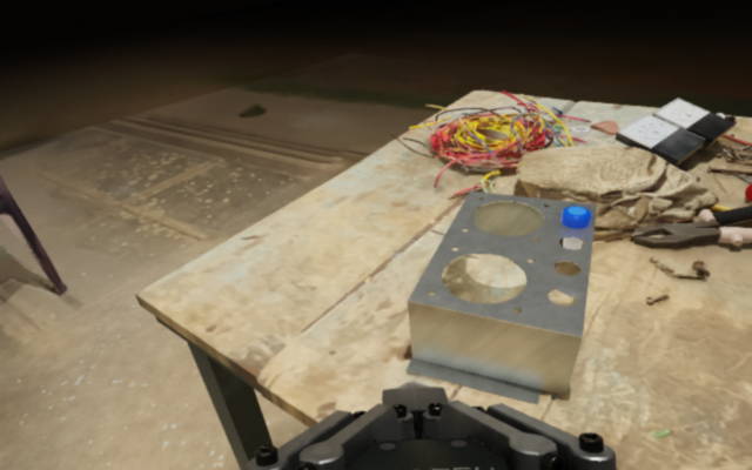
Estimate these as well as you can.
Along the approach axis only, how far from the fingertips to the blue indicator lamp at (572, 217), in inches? 9.1 inches.
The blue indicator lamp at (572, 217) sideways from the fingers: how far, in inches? Right: 6.6 inches.
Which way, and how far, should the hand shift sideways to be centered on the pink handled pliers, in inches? Right: 12.4 inches.
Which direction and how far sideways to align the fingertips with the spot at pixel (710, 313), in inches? Right: 11.1 inches.
